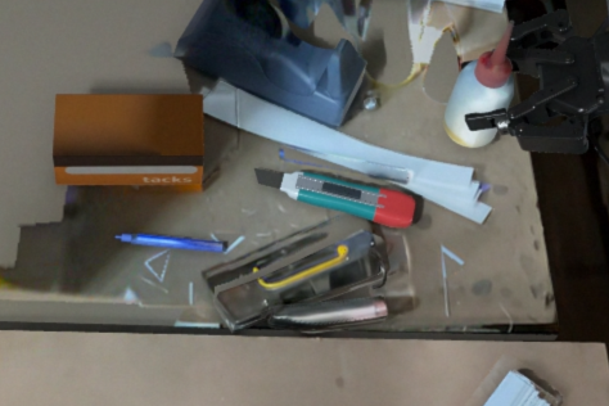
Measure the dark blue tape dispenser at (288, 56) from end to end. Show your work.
Real span ~ 17.5 cm
Edges: (192, 15), (359, 87)
Apparent span = sqrt((359 - 192)**2 + (87 - 15)**2) = 182 px
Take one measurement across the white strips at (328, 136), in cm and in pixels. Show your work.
Real span ~ 27.4 cm
Edges: (213, 89), (480, 198)
Apparent span = sqrt((480 - 213)**2 + (198 - 89)**2) = 288 px
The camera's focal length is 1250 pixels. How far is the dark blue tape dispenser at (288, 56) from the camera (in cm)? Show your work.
Depth = focal length * real span / apparent span = 1250 * 17.5 / 182 = 120.2 cm
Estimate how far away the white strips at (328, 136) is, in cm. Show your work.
Depth = focal length * real span / apparent span = 1250 * 27.4 / 288 = 118.9 cm
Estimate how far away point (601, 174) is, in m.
1.789
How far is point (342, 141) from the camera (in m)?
1.190
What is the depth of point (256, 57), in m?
1.172
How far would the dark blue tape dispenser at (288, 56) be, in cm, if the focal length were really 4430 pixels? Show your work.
Depth = focal length * real span / apparent span = 4430 * 17.5 / 182 = 426.0 cm
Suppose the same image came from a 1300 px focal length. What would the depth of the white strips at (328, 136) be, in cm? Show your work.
Depth = focal length * real span / apparent span = 1300 * 27.4 / 288 = 123.7 cm
